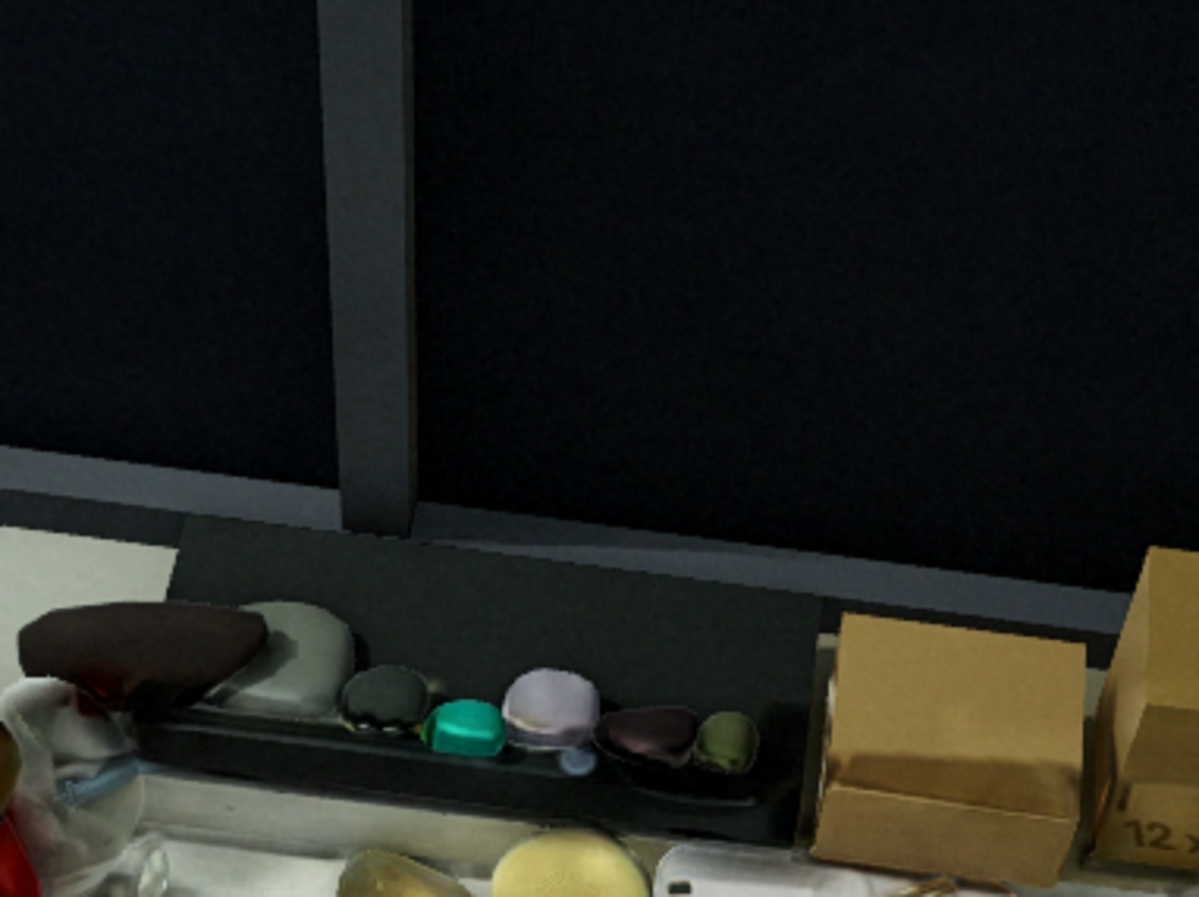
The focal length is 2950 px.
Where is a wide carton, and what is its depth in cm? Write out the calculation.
Pixel: (968, 779)
Endpoints: (825, 734), (1082, 767)
Size in the image = sqrt((1082 - 825)**2 + (767 - 734)**2) = 259 px
Actual size ~ 12.6 cm
Distance from the camera = focal length * actual size / size in the image = 2950 * 12.6 / 259 = 143.5 cm
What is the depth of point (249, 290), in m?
1.41
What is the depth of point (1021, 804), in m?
1.42
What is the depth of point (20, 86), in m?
1.31
